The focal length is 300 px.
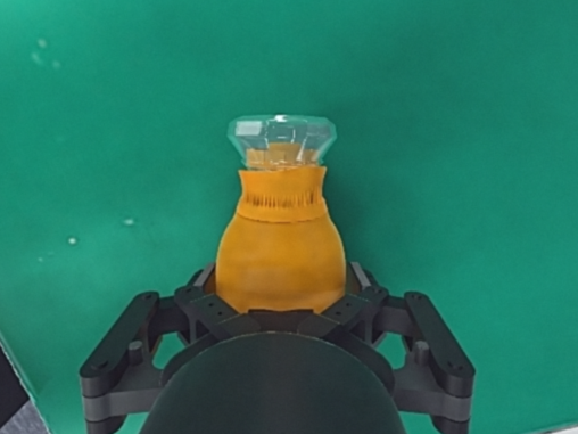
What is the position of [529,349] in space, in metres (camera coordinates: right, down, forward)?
(0.195, 0.105, 0.253)

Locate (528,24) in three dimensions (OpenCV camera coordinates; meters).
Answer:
(0.156, -0.127, 0.184)

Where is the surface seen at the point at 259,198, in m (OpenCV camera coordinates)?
(-0.016, -0.011, 0.161)

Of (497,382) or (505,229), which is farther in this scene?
(497,382)

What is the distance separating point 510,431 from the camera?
0.909ft

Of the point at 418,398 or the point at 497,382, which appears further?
the point at 497,382

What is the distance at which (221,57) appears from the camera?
0.190 metres

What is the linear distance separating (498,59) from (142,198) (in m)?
0.265

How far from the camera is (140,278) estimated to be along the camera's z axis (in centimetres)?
23.7

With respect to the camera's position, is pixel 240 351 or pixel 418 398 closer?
pixel 240 351

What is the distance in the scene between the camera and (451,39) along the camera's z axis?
18.6 cm

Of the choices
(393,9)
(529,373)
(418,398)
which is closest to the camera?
(418,398)

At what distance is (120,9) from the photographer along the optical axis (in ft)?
0.597

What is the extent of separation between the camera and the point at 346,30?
185mm

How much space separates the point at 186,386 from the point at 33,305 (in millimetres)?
248

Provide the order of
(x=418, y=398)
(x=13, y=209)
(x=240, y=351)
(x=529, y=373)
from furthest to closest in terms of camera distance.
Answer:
(x=529, y=373) → (x=13, y=209) → (x=418, y=398) → (x=240, y=351)

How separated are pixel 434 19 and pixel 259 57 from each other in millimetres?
116

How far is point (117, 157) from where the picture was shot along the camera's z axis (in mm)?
210

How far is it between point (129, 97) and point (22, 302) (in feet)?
0.610

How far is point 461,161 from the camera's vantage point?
21.0cm

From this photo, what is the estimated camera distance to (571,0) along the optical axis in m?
0.179

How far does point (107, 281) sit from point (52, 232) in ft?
0.177
